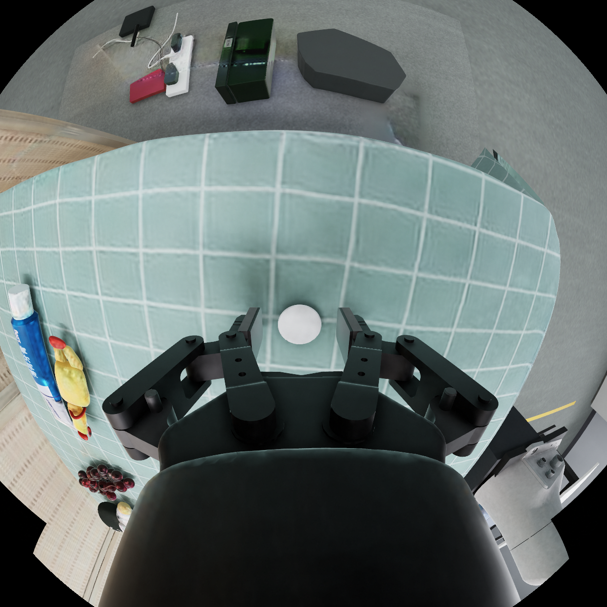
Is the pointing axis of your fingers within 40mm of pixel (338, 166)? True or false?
False.
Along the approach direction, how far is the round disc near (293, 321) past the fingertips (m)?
Estimated 0.007m.
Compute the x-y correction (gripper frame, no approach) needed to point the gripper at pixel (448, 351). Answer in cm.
Go 12.2cm to the right and 3.4cm down.
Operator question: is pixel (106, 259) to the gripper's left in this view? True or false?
True.
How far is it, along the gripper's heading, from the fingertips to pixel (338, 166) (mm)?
13mm more.
